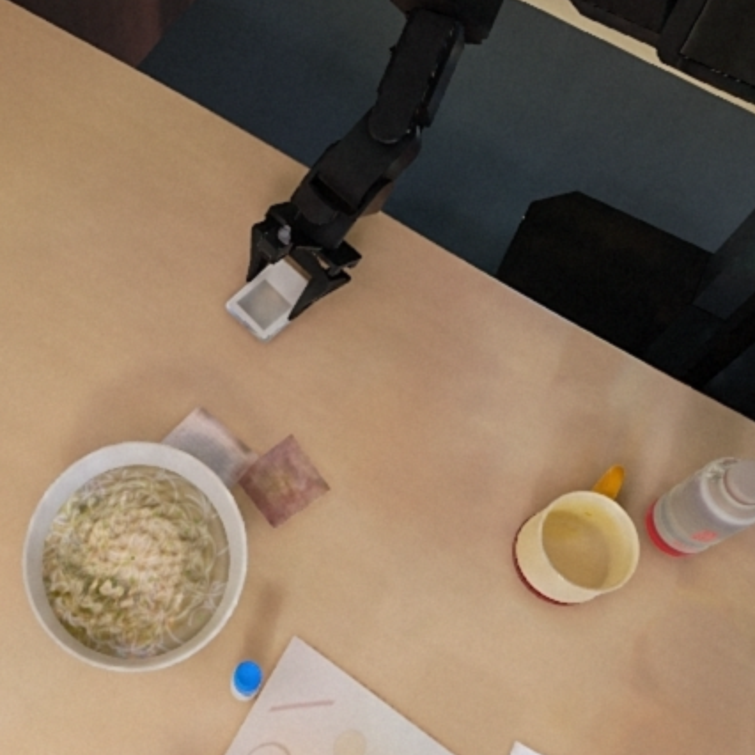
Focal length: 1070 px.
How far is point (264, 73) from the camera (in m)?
2.286
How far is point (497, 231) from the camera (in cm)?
212.2
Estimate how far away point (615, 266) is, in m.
1.806
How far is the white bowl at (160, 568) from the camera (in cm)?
95.8
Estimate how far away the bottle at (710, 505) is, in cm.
96.5
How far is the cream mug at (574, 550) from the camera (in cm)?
106.1
